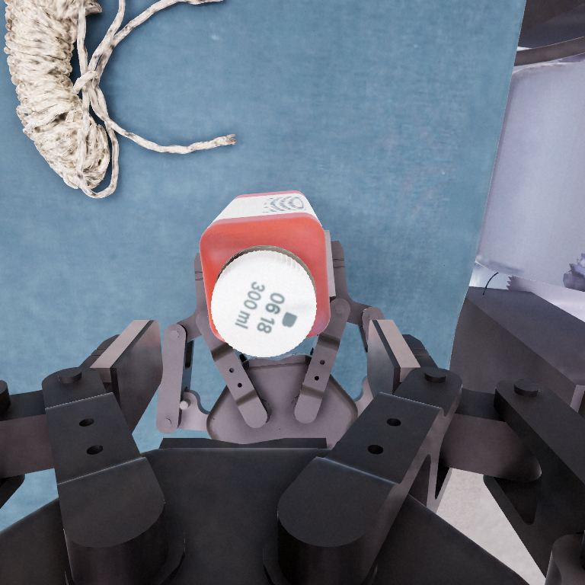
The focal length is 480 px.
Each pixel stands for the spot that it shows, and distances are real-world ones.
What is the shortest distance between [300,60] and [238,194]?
11.2cm

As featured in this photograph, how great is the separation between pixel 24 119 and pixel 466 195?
34.1 cm

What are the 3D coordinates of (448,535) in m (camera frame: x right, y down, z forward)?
(0.022, 0.034, 0.067)

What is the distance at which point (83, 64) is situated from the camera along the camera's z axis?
333 millimetres

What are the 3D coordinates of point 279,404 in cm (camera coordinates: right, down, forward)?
(-0.7, 6.1, 25.9)

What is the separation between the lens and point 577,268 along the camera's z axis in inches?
21.43

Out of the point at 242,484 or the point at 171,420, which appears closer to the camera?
the point at 242,484

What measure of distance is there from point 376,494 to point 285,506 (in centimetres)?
1.2

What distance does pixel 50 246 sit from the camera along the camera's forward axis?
39.8 centimetres

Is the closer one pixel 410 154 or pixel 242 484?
pixel 242 484

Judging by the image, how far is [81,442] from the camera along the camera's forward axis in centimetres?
7.8

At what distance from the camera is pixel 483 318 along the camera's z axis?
654mm

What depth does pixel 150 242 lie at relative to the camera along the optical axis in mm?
399

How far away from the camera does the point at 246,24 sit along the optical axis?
0.354 metres

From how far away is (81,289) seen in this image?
1.342ft

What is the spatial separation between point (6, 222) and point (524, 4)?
0.439m

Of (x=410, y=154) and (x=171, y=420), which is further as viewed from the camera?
(x=410, y=154)

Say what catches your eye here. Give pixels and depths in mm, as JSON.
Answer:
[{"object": "coiled rope", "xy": [46, 107], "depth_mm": 333}]
